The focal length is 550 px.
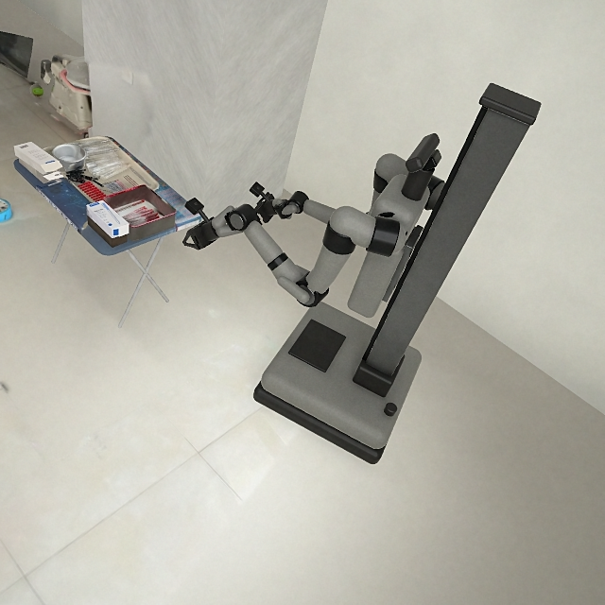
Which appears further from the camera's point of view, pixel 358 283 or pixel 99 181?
pixel 99 181

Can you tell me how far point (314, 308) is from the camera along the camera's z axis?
2.116m

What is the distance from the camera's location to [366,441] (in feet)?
5.909

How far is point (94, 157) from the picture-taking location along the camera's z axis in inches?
79.16

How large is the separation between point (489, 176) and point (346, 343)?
0.890 m

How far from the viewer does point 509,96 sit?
1241 mm

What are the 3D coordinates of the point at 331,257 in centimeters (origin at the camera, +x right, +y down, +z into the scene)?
(7.5, -11.7, 142.9)

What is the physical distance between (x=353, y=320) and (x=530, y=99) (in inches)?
41.69

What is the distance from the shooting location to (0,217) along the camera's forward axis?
7.658 ft

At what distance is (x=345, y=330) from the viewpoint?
206.6 centimetres

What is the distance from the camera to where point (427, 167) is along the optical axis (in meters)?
1.382

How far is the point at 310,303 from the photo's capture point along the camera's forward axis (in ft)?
5.123

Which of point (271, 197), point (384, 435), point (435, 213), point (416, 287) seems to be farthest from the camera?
point (271, 197)

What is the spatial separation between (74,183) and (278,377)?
3.175 ft

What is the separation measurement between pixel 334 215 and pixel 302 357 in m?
0.688

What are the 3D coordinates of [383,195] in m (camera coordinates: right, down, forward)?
(0.213, -0.283, 1.452)

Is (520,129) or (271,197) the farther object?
(271,197)

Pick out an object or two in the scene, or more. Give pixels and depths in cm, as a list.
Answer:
- beige tray [124, 157]: 206.0 cm
- tin box [151, 227]: 178.0 cm
- white pen boxes [35, 155]: 184.9 cm
- white pen box [102, 216]: 171.2 cm
- silver round pot [77, 160]: 190.9 cm
